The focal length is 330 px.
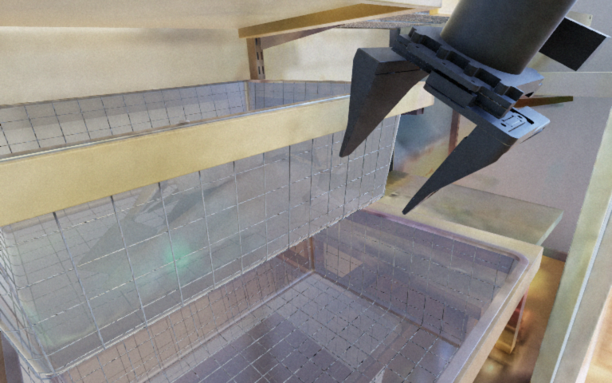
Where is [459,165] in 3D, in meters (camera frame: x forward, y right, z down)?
(0.197, 0.091, -0.015)

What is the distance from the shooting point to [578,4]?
4.096 feet

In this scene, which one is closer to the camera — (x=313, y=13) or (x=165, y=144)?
(x=165, y=144)

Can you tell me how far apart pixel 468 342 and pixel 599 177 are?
47.1 centimetres

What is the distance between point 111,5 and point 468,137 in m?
0.420

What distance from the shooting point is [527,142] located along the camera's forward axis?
1.506 m

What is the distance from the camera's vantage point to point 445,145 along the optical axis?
5.467ft

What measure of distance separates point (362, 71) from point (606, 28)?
154.4 cm

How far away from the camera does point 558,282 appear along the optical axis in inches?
55.36

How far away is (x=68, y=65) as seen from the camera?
1.849ft

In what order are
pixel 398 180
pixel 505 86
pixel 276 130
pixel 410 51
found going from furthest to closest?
pixel 398 180 > pixel 276 130 > pixel 410 51 > pixel 505 86

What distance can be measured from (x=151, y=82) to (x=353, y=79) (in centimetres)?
56.5

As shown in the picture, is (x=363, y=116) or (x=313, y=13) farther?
(x=313, y=13)

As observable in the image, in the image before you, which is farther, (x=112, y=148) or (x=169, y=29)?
(x=169, y=29)

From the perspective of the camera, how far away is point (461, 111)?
187 millimetres

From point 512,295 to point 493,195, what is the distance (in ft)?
2.489

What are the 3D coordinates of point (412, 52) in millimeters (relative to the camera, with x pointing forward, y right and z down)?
(197, 64, -83)

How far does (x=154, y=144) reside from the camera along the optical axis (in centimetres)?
23.1

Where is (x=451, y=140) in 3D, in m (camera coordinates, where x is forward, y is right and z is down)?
(1.671, 0.736, -0.260)

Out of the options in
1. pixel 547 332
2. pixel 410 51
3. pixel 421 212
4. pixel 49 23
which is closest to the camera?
pixel 410 51

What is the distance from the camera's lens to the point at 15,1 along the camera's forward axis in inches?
12.98

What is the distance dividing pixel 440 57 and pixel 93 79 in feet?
2.038

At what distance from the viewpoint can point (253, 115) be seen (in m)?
0.290
